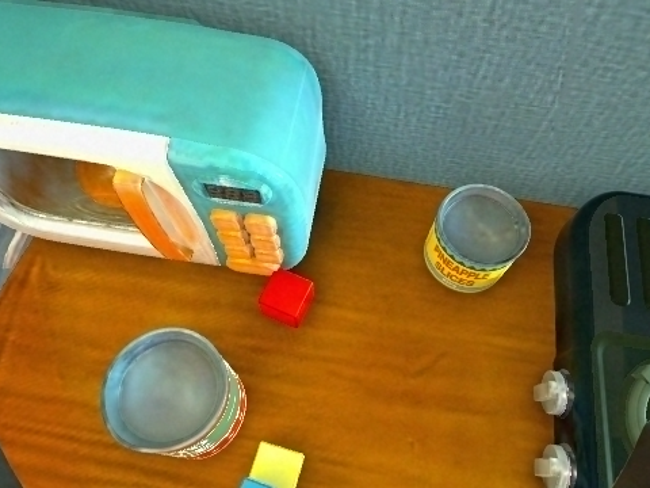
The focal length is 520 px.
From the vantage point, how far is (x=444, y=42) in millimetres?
302

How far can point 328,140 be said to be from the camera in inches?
16.21

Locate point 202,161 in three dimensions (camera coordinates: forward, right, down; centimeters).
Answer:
(26.7, -6.2, -4.2)

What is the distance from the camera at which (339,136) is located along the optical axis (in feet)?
1.326

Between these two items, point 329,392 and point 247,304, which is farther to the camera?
point 247,304

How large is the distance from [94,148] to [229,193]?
0.231ft

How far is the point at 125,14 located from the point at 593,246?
0.348m

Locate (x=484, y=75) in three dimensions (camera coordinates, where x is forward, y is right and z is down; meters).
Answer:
(0.319, 0.100, -0.105)

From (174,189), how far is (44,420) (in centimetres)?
19.4

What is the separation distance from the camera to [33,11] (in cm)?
31.0

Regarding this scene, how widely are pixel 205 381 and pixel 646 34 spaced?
1.015 ft

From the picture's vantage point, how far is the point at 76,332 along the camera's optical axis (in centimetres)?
38.3

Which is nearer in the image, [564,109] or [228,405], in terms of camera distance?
[228,405]

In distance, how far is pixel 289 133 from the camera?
28.8cm

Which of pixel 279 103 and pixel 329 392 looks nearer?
pixel 279 103

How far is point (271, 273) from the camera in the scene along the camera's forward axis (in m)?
0.376

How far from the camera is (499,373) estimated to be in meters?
0.370
